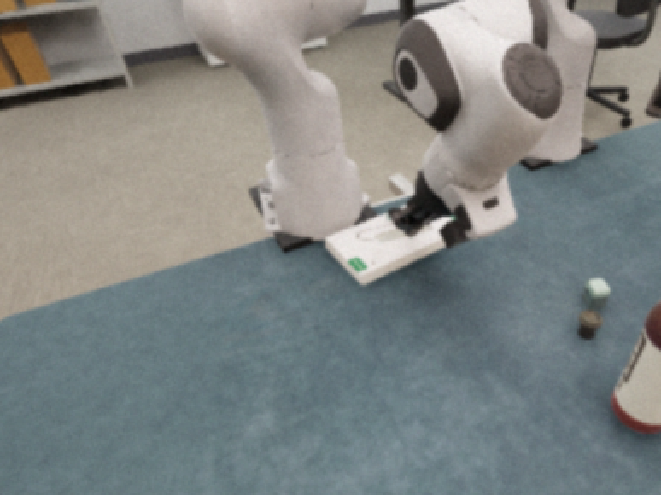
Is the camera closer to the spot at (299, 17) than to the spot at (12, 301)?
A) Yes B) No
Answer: A
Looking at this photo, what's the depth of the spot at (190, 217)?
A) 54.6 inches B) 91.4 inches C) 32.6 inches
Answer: B
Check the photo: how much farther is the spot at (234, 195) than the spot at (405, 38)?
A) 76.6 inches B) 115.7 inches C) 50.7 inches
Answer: A
